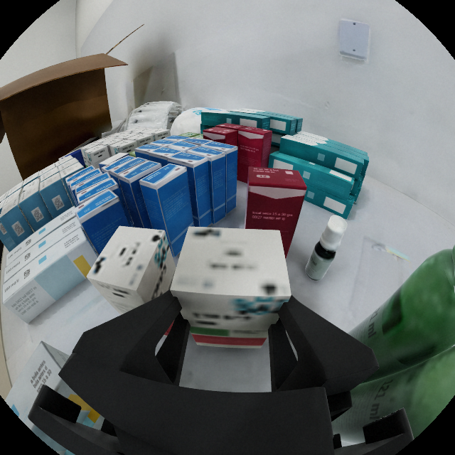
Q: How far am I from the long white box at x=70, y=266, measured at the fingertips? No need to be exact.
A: 19 cm
